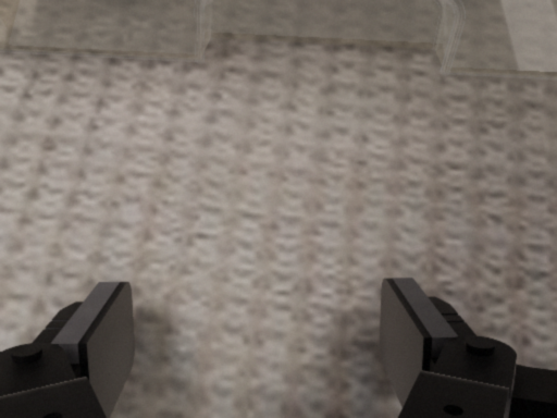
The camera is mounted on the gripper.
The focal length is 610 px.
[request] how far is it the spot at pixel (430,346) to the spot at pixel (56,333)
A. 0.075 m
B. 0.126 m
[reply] A
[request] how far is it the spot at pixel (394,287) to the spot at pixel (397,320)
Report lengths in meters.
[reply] 0.008 m.
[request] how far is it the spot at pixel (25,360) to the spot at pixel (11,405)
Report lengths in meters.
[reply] 0.023 m.
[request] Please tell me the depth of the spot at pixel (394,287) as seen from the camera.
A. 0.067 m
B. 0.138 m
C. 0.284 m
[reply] B
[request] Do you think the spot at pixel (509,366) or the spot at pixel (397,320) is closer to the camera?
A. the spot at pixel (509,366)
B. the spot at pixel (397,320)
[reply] A
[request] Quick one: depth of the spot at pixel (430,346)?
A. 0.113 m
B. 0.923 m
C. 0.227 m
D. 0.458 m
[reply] A
